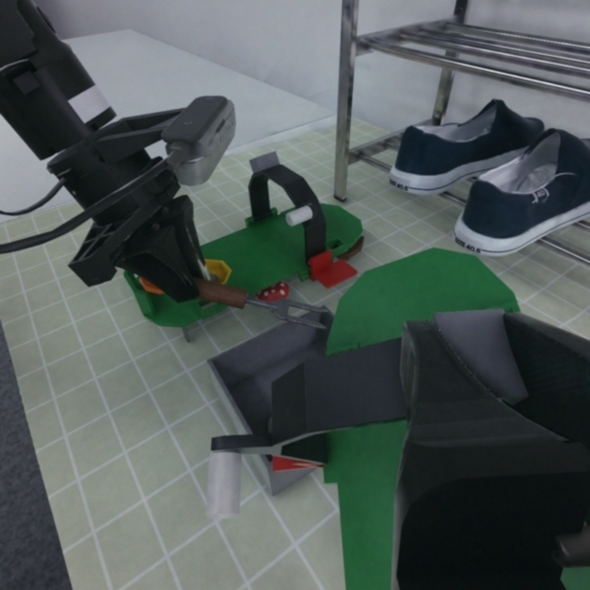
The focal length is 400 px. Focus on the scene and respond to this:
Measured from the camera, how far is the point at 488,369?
4.28 inches

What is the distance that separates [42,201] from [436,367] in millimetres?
248

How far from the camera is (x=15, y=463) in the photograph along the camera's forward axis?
3.654 ft

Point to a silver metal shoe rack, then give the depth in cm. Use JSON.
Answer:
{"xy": [444, 27], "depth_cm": 56.1}

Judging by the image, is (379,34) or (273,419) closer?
(273,419)

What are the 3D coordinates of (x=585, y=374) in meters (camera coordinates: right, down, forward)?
(0.062, 0.017, 0.085)

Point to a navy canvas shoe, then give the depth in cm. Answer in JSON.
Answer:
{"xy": [552, 184], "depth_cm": 39.9}

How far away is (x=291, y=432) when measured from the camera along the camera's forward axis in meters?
0.146

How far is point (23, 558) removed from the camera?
94.4cm

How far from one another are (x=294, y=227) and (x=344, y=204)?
0.510ft

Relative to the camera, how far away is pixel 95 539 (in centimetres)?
29.5

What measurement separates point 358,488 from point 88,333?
0.360m

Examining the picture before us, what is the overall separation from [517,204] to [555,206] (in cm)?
6.5

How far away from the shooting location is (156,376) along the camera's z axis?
39.9 centimetres

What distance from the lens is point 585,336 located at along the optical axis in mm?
415

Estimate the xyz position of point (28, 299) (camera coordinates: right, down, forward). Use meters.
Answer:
(-0.326, 0.006, 0.489)

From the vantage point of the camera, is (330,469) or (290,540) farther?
(290,540)

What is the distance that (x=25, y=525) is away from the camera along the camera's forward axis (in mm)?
996

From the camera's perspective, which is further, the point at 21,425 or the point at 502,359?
the point at 21,425

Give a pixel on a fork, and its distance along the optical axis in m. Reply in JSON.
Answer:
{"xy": [276, 307], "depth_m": 0.346}
